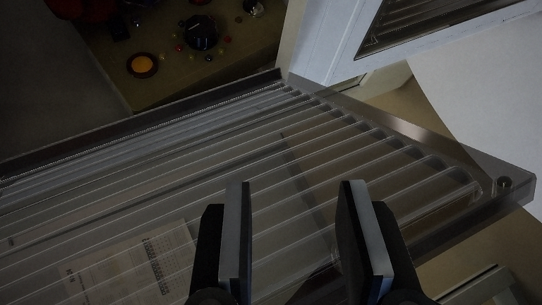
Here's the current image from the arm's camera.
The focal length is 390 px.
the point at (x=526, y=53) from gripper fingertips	44.8 cm
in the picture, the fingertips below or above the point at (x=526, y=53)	below
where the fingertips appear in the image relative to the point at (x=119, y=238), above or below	above
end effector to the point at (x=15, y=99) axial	18.1 cm
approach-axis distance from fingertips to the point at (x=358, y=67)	21.8 cm
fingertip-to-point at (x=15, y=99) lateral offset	20.6 cm to the left
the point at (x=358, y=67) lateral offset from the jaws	6.6 cm to the right
